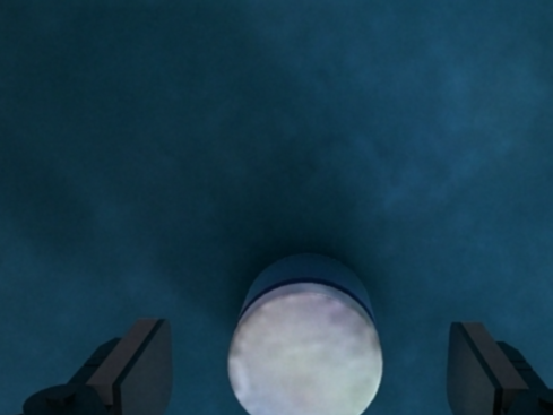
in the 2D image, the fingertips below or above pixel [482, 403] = above
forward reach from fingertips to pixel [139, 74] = 33 mm
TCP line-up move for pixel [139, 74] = left 48 mm; up 70 mm
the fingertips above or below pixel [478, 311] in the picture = below
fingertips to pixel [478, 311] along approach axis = 34 mm
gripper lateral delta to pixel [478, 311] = right 52 mm
